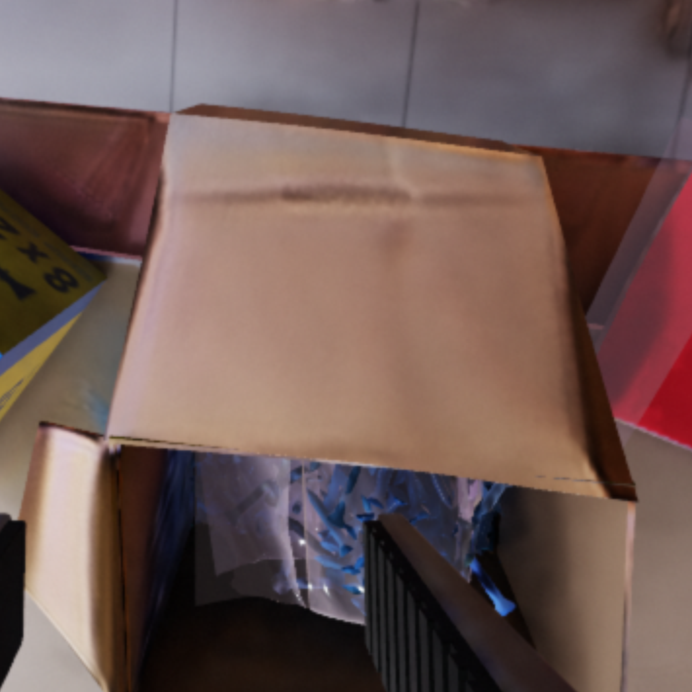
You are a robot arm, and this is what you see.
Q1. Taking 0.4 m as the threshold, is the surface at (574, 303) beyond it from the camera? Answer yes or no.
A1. No

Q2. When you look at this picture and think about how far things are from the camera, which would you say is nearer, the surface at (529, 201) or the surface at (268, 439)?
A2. The surface at (268, 439)

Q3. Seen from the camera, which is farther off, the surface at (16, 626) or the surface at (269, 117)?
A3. The surface at (269, 117)

